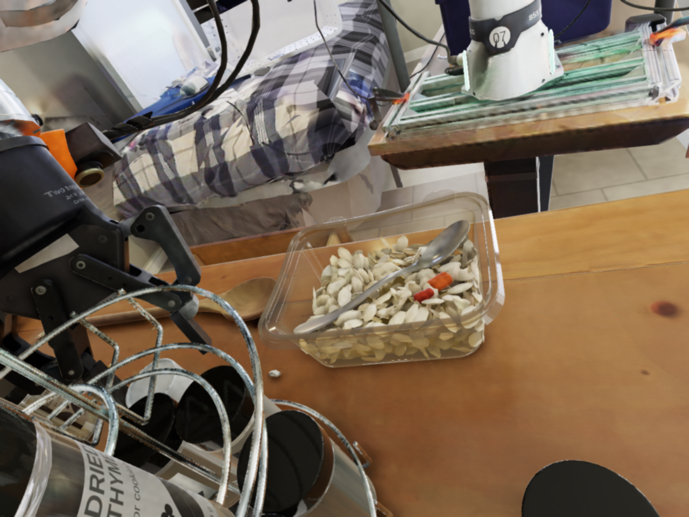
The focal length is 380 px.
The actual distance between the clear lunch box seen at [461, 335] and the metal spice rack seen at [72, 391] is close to 8.7 inches.
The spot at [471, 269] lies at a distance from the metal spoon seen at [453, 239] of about 1.6 inches.
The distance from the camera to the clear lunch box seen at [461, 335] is 10.4 inches.
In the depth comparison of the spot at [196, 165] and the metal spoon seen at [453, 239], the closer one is the metal spoon seen at [453, 239].
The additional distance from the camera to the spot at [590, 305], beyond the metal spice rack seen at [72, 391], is 6.2 inches.
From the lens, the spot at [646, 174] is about 58.9 inches away.
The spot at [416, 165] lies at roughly 35.3 inches from the camera.
